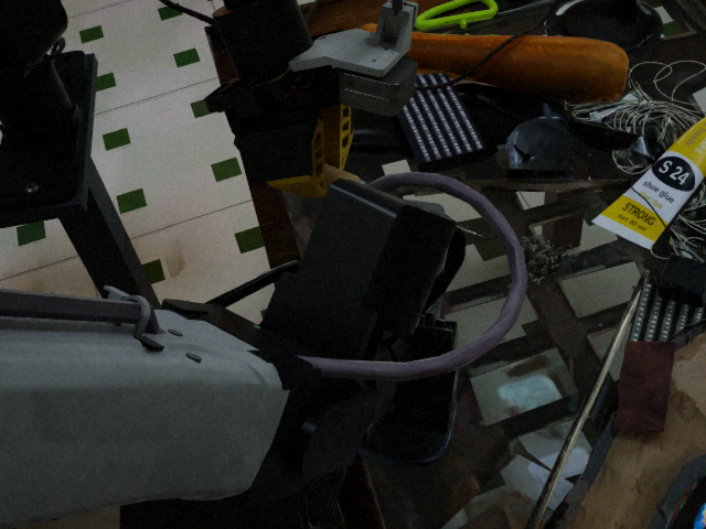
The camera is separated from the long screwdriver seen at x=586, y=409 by 566 mm.
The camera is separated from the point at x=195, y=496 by 308 mm.
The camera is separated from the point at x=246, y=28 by 579 mm.
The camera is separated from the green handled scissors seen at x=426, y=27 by 841 mm.
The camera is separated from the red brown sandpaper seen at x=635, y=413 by 554 mm.
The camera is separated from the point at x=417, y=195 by 711 mm.
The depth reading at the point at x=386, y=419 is 523 mm.
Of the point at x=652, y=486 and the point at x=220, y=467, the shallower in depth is the point at x=220, y=467.
